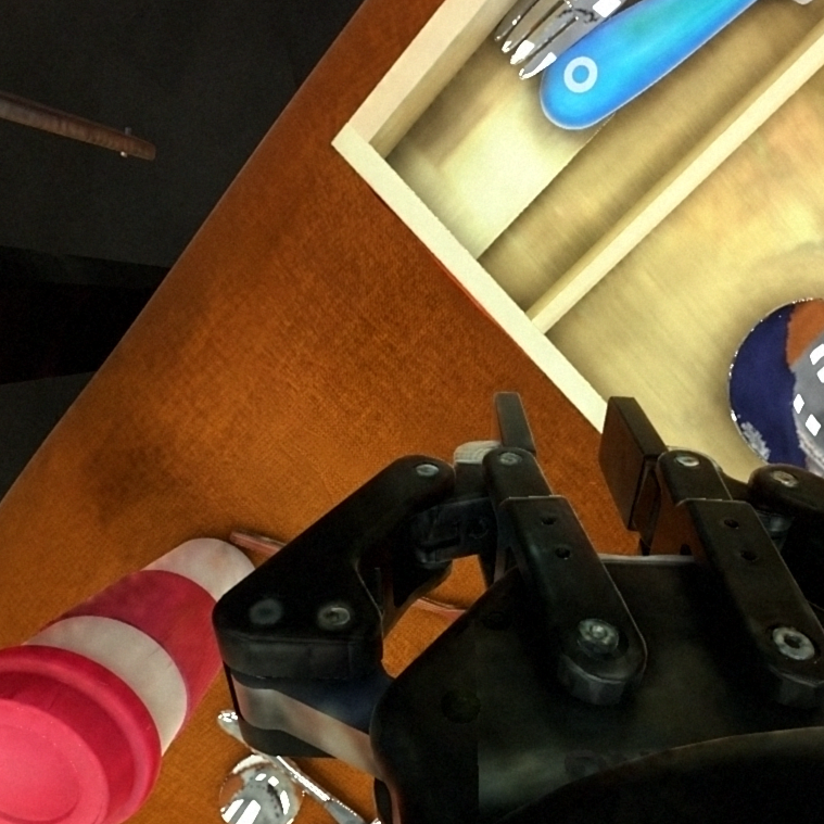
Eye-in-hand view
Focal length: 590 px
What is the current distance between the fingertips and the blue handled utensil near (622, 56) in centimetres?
12.0
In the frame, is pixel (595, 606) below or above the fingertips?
below
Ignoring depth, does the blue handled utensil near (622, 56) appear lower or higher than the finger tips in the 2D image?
higher
